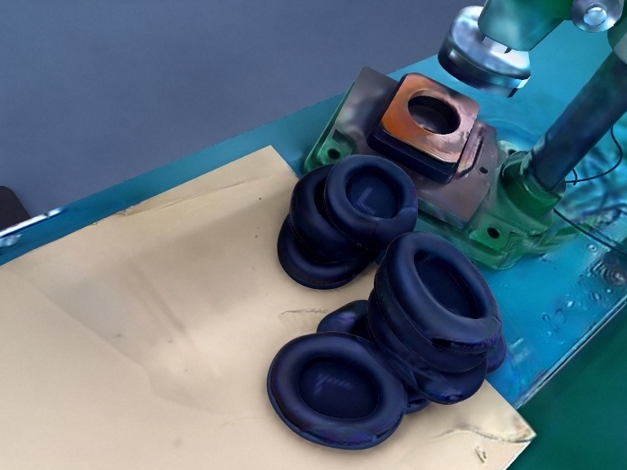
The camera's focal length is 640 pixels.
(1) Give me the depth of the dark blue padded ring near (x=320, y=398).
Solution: About 17.9 inches
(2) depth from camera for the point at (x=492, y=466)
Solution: About 18.7 inches
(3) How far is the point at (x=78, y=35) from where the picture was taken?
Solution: About 64.7 inches
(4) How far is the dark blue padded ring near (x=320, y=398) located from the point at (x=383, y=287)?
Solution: About 3.7 inches
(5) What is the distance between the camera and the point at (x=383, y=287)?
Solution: About 17.1 inches
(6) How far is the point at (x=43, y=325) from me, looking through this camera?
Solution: About 17.5 inches
